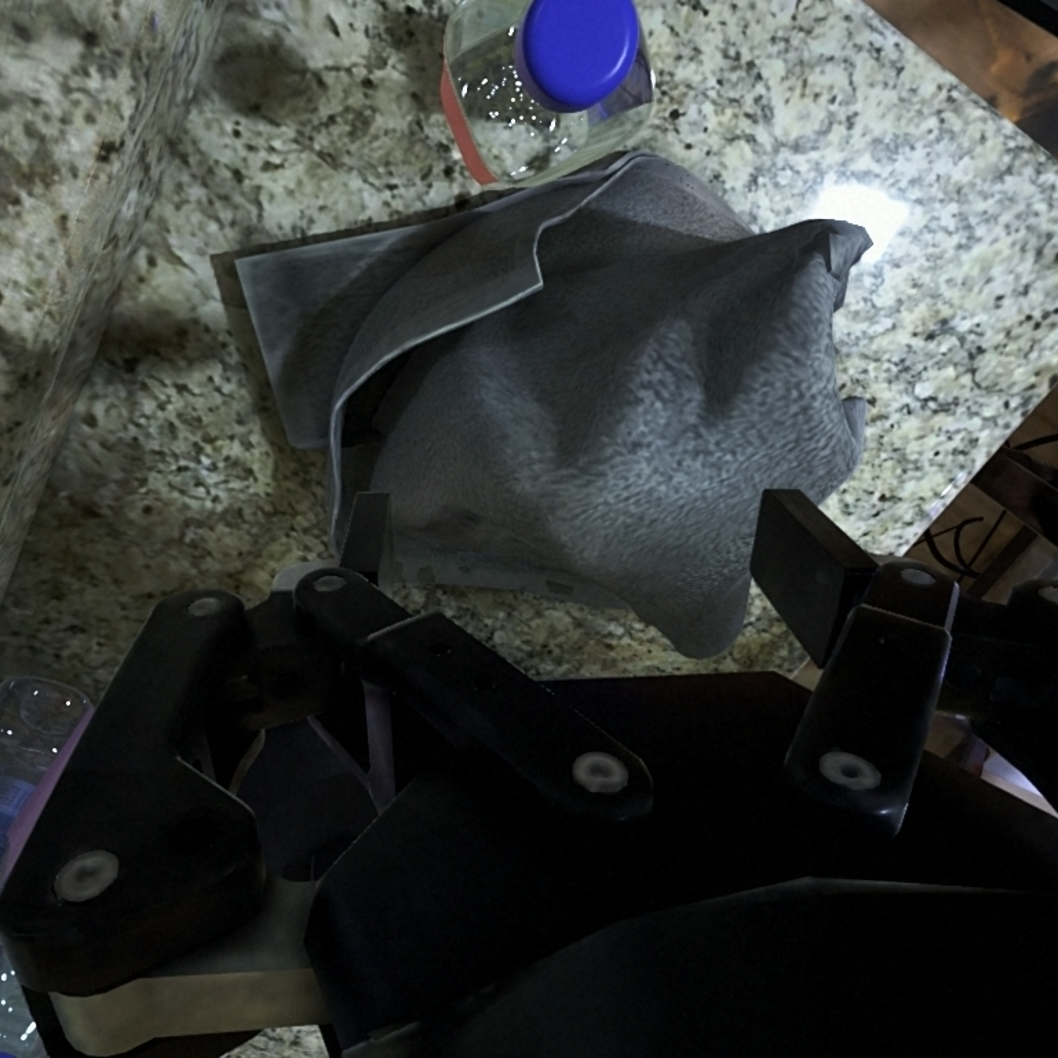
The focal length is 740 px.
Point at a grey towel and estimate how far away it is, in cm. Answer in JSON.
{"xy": [482, 401], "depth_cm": 27.6}
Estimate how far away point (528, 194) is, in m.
0.350
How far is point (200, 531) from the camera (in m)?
0.440
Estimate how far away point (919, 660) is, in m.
0.092
